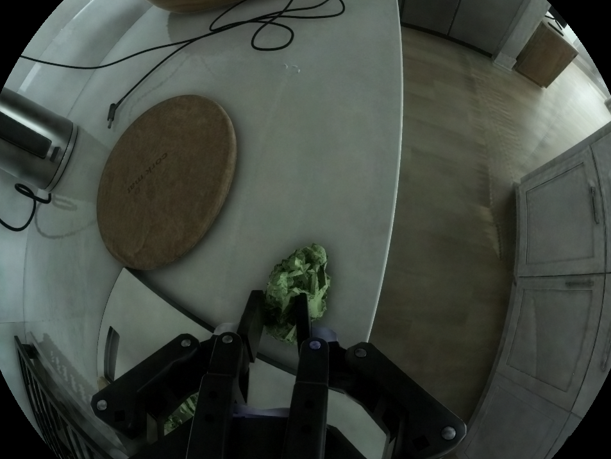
What depth does the camera see the black cable at (111, 118) at? Tell me briefly.
21.5cm, roughly.
Tell me the distance between the camera and pixel (358, 257). Tell me briefly.
Depth: 15.9cm.
Hey, which is nearer the camera, the round cork trivet at (174, 198) or the green vegetable at (307, 267)? Tell me briefly.
The green vegetable, by the look of it.
Which is at a greater distance from the camera, pixel (491, 250) or the silver electric kettle at (53, 160)? Tell me briefly.
Looks like pixel (491, 250).
Order pixel (148, 148) and pixel (420, 199) by distance to the camera: which is closest? Tell me briefly.
Going with pixel (148, 148).
Tell me the distance between the camera and pixel (223, 314). Tell me briefly.
Somewhere near 16.1cm.
how far apart the green vegetable at (307, 267) and the silver electric kettle at (53, 160)
Tell me briefly.
41.5cm
Which is at less depth: pixel (299, 166) or pixel (342, 362)? Tell me briefly.
Going with pixel (342, 362).
